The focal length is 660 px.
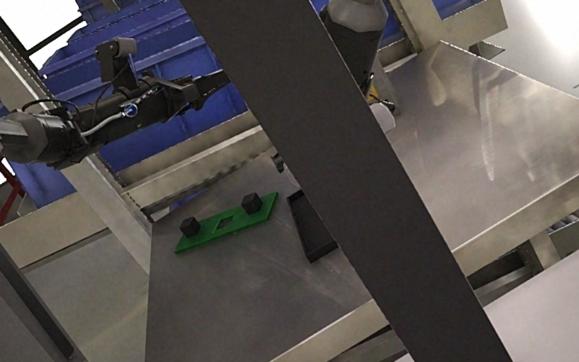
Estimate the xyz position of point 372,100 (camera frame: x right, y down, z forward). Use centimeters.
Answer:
(12.3, -12.0, 96.9)

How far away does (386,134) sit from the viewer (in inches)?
19.01

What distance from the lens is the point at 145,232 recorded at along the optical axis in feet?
3.797

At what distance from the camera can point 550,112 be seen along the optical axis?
2.510 feet

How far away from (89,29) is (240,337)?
187.3cm

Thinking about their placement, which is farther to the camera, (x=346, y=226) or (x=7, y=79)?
(x=7, y=79)

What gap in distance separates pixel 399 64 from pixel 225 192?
0.382 meters

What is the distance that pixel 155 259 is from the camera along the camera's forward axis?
1027 mm

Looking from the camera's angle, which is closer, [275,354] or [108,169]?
[275,354]

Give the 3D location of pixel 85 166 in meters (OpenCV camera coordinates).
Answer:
(-0.341, -0.024, 1.098)

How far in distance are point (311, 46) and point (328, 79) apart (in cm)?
2.1

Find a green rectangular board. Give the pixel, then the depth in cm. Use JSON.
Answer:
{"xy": [248, 212], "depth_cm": 95.1}

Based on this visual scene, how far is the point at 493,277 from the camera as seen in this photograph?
141.4 cm

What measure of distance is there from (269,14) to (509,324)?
406 mm

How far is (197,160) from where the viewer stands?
1146 mm

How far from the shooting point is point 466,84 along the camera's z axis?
3.085 feet

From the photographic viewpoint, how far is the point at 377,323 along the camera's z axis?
67.3 cm

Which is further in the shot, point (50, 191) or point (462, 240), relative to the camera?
point (50, 191)
